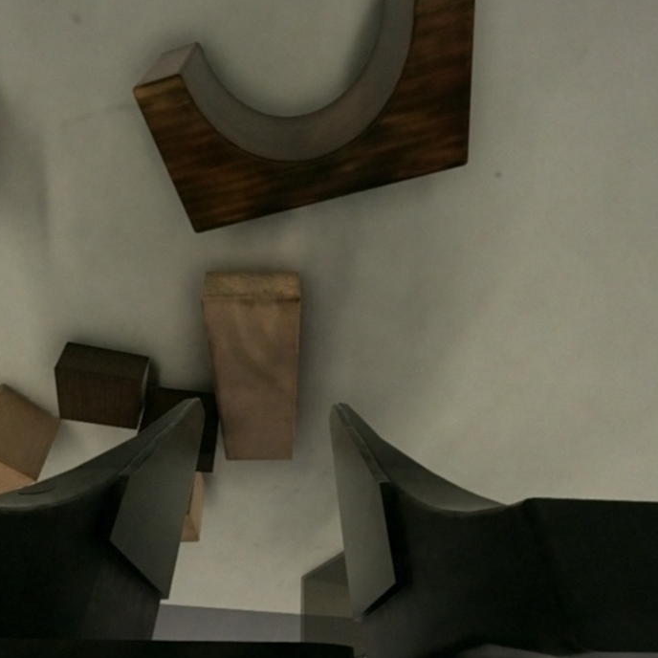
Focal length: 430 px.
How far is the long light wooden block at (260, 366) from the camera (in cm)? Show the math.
Physical size ≈ 3.0 cm
Endpoints: (211, 366), (297, 366)
Size in the image = 297 − 211 = 86 px
Distance from the camera = focal length × physical size ÷ size in the image = 430 × 3.0 ÷ 86 = 15.0 cm
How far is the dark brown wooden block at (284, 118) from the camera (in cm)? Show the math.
Physical size ≈ 5.9 cm
Endpoints: (162, 159), (472, 56)
Size in the image = √((472 − 162)² + (159 − 56)²) = 327 px
Distance from the camera = focal length × physical size ÷ size in the image = 430 × 5.9 ÷ 327 = 7.8 cm
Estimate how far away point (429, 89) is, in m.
0.079
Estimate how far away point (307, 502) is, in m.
0.257
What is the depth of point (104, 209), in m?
0.126
